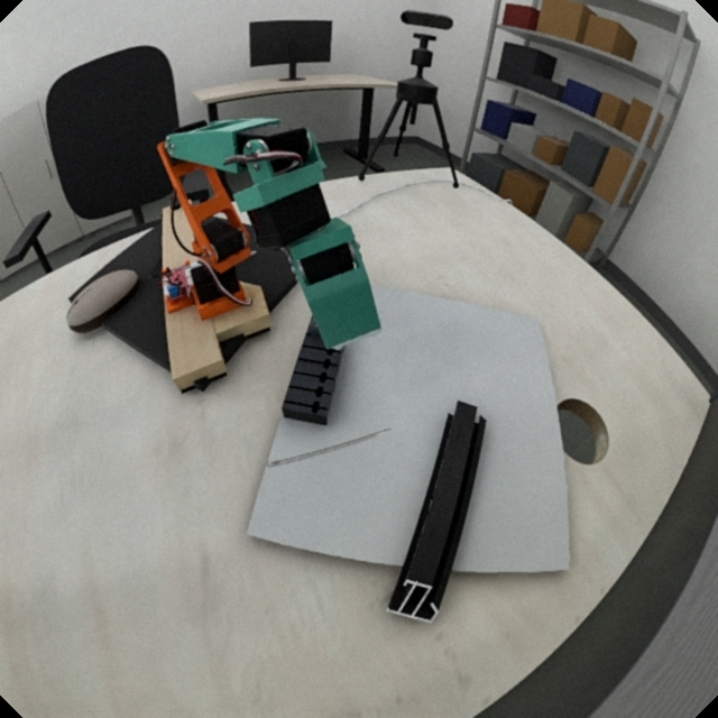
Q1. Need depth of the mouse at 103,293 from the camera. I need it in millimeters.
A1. 326 millimetres

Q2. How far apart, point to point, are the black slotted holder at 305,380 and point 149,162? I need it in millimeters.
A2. 1059 millimetres

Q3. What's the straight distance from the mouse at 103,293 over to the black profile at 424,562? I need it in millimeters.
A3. 434 millimetres

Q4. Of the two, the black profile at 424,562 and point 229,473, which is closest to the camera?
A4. the black profile at 424,562

